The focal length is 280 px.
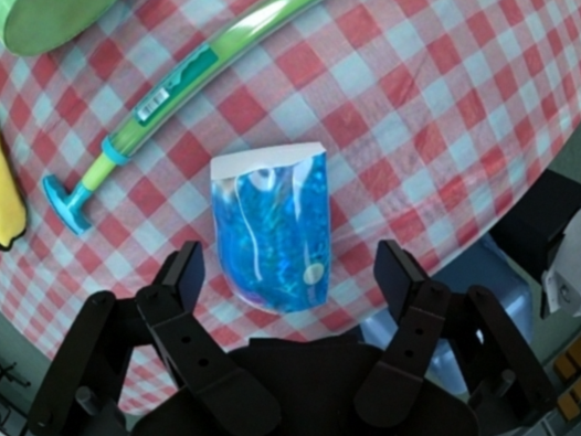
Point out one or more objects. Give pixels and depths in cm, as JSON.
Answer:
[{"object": "green toy water pump", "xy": [147, 109], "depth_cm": 18.4}, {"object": "blue plastic pack", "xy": [257, 192], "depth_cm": 18.2}]

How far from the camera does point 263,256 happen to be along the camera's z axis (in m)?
0.201

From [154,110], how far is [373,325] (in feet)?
2.755

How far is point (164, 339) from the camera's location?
0.207ft

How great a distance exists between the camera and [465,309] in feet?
0.288

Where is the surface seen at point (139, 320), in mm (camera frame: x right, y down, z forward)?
(-50, 35, 82)

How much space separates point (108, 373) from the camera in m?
0.066

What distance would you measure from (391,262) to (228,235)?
0.423ft

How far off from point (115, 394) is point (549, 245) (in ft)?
1.673

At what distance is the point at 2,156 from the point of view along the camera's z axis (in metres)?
0.194

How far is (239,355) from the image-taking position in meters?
0.068

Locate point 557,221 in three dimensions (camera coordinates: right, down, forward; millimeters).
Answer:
(423, 12, 309)

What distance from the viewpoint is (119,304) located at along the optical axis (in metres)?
0.086

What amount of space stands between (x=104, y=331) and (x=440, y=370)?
0.458m

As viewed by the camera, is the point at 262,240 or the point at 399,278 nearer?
the point at 399,278

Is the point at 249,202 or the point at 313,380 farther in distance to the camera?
the point at 249,202

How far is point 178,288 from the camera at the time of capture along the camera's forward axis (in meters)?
0.094

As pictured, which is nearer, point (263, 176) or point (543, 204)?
point (263, 176)
